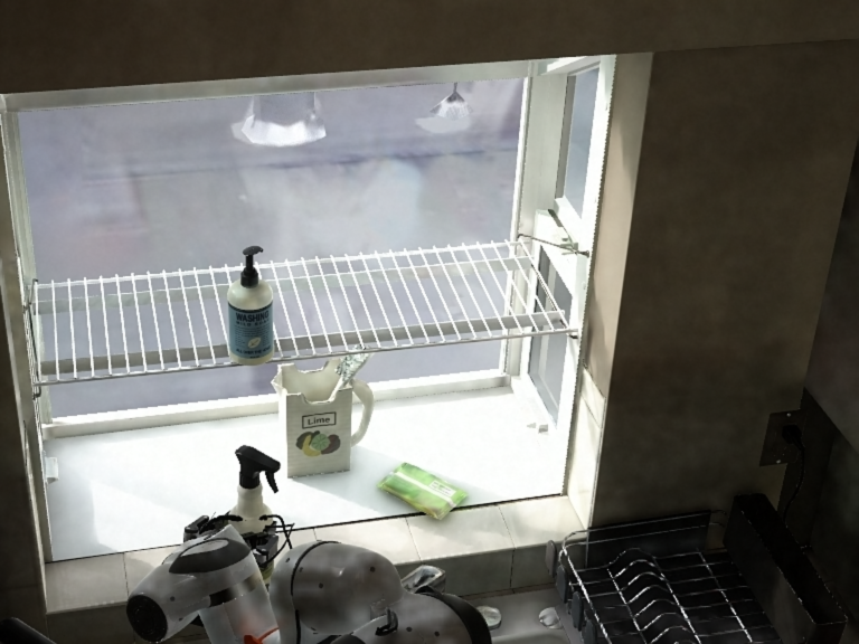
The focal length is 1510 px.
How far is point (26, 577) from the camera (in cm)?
223.8
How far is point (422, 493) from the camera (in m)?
2.527
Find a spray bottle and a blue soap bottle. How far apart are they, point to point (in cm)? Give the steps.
Spray bottle: at (249, 498), depth ~ 226.6 cm
Blue soap bottle: at (248, 308), depth ~ 220.9 cm
Offset across the image ~ 28.4 cm
Depth offset = 226.6 - 220.9 = 5.7 cm
Total distance = sqrt(offset across the image**2 + depth offset**2) = sqrt(28.4**2 + 5.7**2) = 29.0 cm
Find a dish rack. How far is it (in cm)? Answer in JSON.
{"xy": [647, 546], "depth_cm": 250.3}
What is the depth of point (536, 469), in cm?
261.8
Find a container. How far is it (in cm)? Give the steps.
Pixel: (313, 446)
Edge pixels: (320, 369), (333, 474)
Size in pixels = sqrt((333 - 320)**2 + (474 - 369)**2) = 106 px
True size ~ 18.1 cm
Distance = focal length * true size / size in pixels = 1510 * 18.1 / 106 = 257.8 cm
